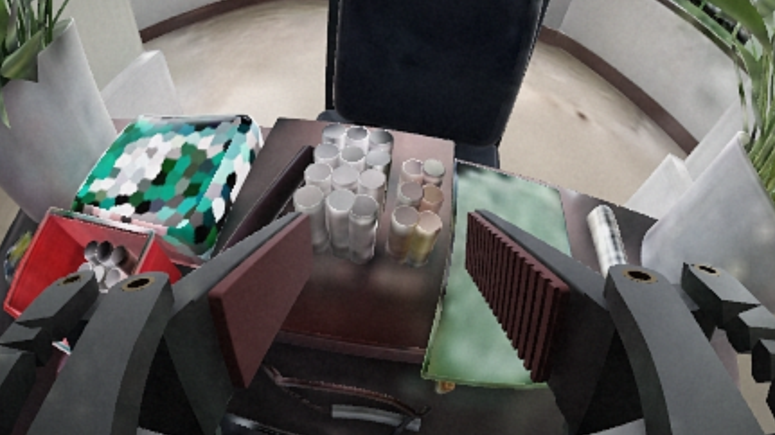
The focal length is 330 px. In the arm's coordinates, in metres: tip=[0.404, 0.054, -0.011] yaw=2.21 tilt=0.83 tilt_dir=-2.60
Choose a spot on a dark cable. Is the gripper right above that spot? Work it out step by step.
Dark cable: at (286, 389)
Where the gripper would land: (376, 307)
Error right in the image ≈ -0.054 m
Error up in the image ≈ -0.046 m
Image right, in the arm's axes = (cos(yaw), sin(yaw)) = (cos(2.21), sin(2.21)) = (-0.597, 0.803)
Image up, in the arm's axes = (-sin(yaw), cos(yaw)) = (-0.803, -0.597)
Move = error right * image right + error up * image up = -0.054 * (-0.597, 0.803) + (-0.046) * (-0.803, -0.597) = (0.069, -0.016) m
Goal = tip + move = (0.404, 0.054) + (0.069, -0.016) = (0.473, 0.038) m
Length of the move = sqrt(0.069^2 + (-0.016)^2) = 0.071 m
Lined up (within 0.02 m)? 0.071 >= 0.02, so no
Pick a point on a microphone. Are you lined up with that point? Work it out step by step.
Microphone: at (612, 236)
Where the gripper would land: (376, 307)
Error right in the image ≈ 0.205 m
Error up in the image ≈ 0.066 m
Image right, in the arm's axes = (cos(yaw), sin(yaw)) = (cos(2.21), sin(2.21)) = (-0.597, 0.803)
Image up, in the arm's axes = (-sin(yaw), cos(yaw)) = (-0.803, -0.597)
Move = error right * image right + error up * image up = 0.205 * (-0.597, 0.803) + 0.066 * (-0.803, -0.597) = (-0.175, 0.125) m
Goal = tip + move = (0.404, 0.054) + (-0.175, 0.125) = (0.229, 0.179) m
Length of the move = sqrt((-0.175)^2 + 0.125^2) = 0.215 m
Lined up (within 0.02 m)? 0.215 >= 0.02, so no
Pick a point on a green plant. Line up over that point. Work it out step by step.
Green plant: at (730, 209)
Where the gripper would land: (376, 307)
Error right in the image ≈ 0.258 m
Error up in the image ≈ 0.035 m
Image right, in the arm's axes = (cos(yaw), sin(yaw)) = (cos(2.21), sin(2.21)) = (-0.597, 0.803)
Image up, in the arm's axes = (-sin(yaw), cos(yaw)) = (-0.803, -0.597)
Move = error right * image right + error up * image up = 0.258 * (-0.597, 0.803) + 0.035 * (-0.803, -0.597) = (-0.182, 0.186) m
Goal = tip + move = (0.404, 0.054) + (-0.182, 0.186) = (0.222, 0.240) m
Length of the move = sqrt((-0.182)^2 + 0.186^2) = 0.260 m
Lined up before the move (within 0.02 m)? 0.260 >= 0.02, so no
